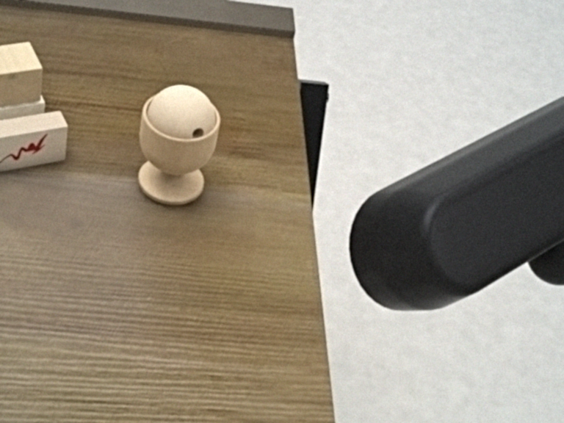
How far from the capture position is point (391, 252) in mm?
252

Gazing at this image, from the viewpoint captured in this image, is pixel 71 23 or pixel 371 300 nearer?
pixel 71 23

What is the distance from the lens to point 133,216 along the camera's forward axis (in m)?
0.73

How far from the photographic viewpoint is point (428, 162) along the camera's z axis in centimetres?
194.2

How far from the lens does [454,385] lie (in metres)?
1.62

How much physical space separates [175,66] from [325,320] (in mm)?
865

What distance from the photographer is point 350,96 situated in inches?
79.88

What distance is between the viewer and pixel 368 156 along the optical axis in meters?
1.93

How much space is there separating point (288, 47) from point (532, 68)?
1.39 m

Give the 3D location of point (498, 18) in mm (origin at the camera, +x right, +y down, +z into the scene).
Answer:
(424, -378, 2287)

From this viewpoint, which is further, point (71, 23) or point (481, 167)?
point (71, 23)

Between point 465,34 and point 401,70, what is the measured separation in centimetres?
20.0

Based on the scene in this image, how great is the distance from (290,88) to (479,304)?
0.96m

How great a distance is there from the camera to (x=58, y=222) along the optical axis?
2.352 feet

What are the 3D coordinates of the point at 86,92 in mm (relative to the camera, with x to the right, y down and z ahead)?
(-135, -82, 806)

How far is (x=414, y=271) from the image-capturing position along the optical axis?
249 mm

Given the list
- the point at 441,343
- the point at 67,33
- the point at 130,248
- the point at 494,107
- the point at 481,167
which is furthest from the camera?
the point at 494,107
